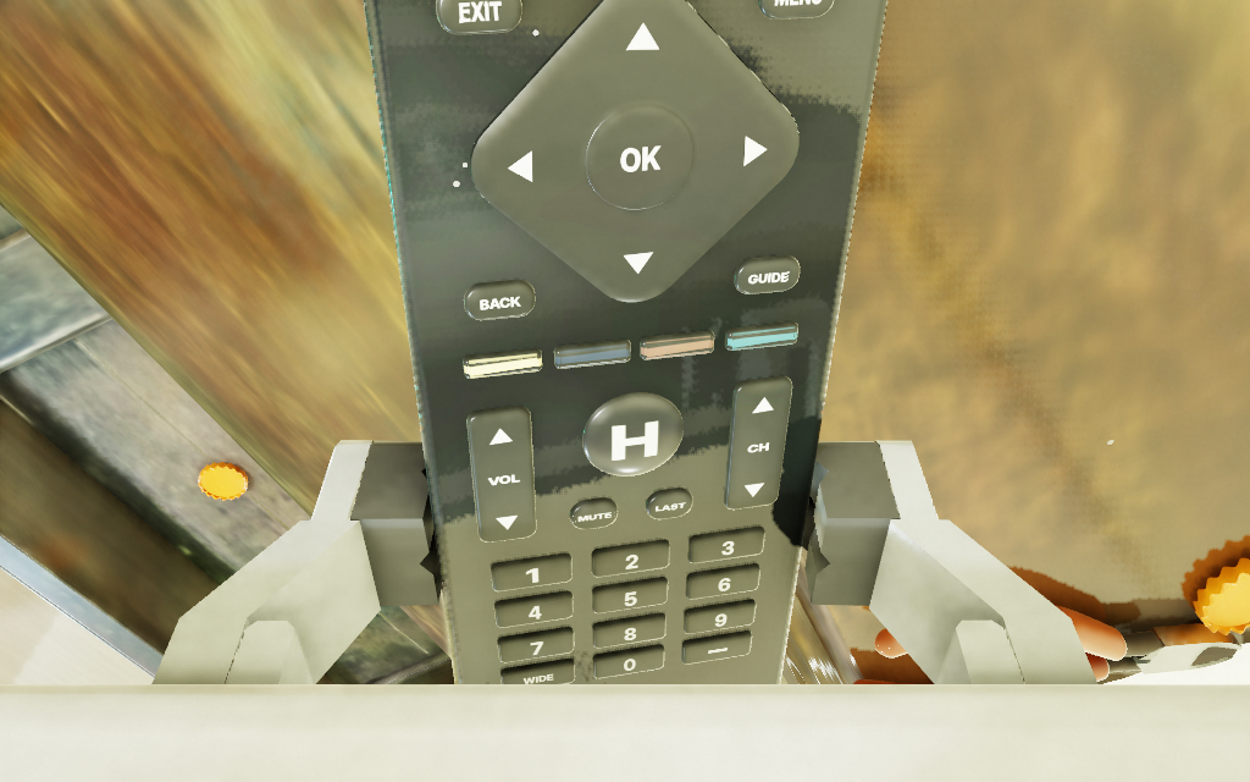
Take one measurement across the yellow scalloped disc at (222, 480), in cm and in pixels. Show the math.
True span ≈ 3.2 cm
Edges: (199, 477), (247, 485)
Span in the image = √((247 − 199)² + (485 − 477)²) = 49 px
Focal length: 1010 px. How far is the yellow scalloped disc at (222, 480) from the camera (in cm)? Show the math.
Depth = focal length × true span ÷ span in the image = 1010 × 3.2 ÷ 49 = 66.0 cm
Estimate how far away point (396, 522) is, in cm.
13.1
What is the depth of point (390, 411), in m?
0.336
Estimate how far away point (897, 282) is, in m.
0.220
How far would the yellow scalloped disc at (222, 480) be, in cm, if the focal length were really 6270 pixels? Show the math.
Depth = focal length × true span ÷ span in the image = 6270 × 3.2 ÷ 49 = 409.5 cm
